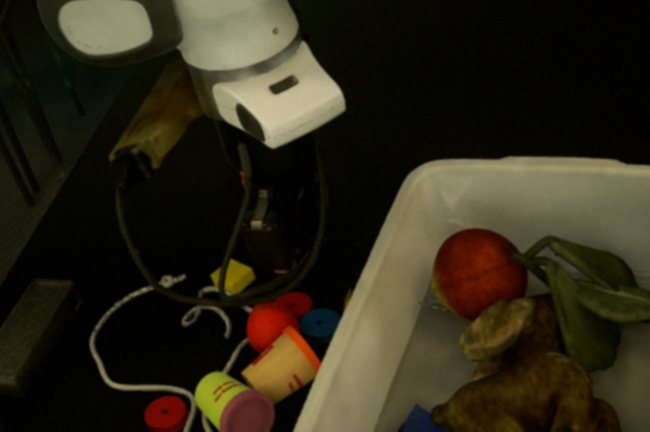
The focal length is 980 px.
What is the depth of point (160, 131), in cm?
73.5
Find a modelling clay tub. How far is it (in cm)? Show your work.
Pixel: (212, 393)
Edge pixels: (204, 412), (231, 377)
Size in the image = √((231 - 204)² + (412 - 377)²) = 44 px
Actual size ≈ 3.5 cm
Distance = focal length × actual size / size in the image = 980 × 3.5 / 44 = 78.0 cm
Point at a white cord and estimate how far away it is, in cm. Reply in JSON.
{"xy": [92, 346], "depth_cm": 91.2}
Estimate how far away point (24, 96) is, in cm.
240.9
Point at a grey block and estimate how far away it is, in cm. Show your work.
Pixel: (56, 302)
Edge pixels: (4, 321), (52, 353)
Size in the image = √((52 - 4)² + (353 - 321)²) = 58 px
Actual size ≈ 5.6 cm
Distance = focal length × actual size / size in the image = 980 × 5.6 / 58 = 94.6 cm
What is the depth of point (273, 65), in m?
0.697
